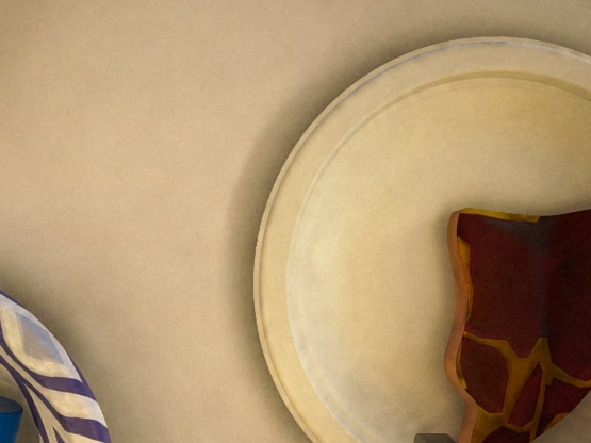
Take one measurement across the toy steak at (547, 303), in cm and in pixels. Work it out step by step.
True span: about 6.9 cm
Edge pixels: (547, 215), (547, 429)
Span in the image = 429 - 215 = 214 px
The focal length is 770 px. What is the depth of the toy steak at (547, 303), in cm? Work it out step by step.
Distance = focal length * true span / span in the image = 770 * 6.9 / 214 = 24.8 cm
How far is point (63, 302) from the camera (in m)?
0.25
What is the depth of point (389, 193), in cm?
25.5
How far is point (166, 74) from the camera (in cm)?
25.1
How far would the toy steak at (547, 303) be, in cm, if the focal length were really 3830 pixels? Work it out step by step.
Distance = focal length * true span / span in the image = 3830 * 6.9 / 214 = 123.5 cm
